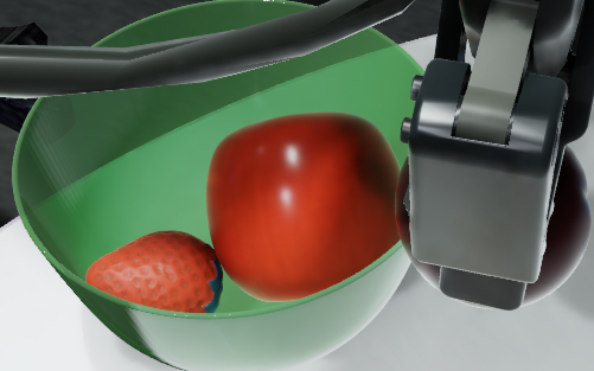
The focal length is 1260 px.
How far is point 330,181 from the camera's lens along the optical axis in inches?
17.42

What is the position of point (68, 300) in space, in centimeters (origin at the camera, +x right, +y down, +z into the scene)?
(-9.2, 4.6, 50.6)

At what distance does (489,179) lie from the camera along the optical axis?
9.24 inches

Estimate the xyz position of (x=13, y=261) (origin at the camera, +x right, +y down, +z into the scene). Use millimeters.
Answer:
(-118, 31, 521)

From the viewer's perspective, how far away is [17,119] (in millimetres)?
629

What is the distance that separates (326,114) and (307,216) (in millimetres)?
42

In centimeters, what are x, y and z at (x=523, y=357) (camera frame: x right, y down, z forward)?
(8.6, 6.5, 47.7)

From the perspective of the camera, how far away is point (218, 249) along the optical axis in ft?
1.53

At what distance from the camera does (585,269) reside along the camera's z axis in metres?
0.50

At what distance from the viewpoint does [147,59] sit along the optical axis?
15.3cm

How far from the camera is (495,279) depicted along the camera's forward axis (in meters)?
0.32

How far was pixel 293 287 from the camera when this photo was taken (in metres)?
0.45

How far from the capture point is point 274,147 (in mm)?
447
